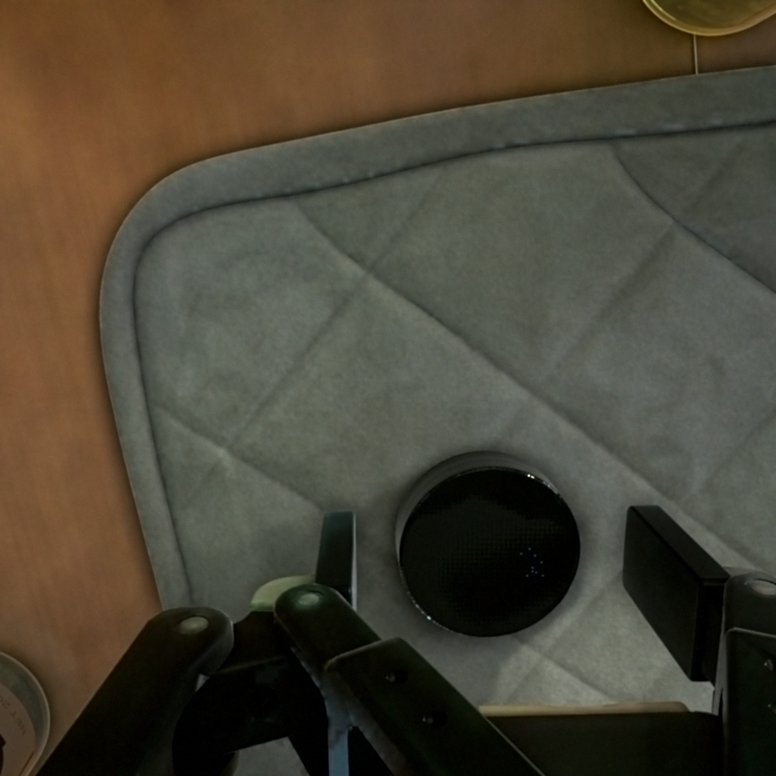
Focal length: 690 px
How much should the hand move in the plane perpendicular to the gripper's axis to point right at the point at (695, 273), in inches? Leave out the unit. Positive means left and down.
(-2.0, -2.5)
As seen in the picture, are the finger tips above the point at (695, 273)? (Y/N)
N
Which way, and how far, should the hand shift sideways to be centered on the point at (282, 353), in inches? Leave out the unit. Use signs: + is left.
+2.0
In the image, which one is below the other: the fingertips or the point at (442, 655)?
the point at (442, 655)
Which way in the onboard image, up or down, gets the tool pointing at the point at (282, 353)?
up
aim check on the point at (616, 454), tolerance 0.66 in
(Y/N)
N
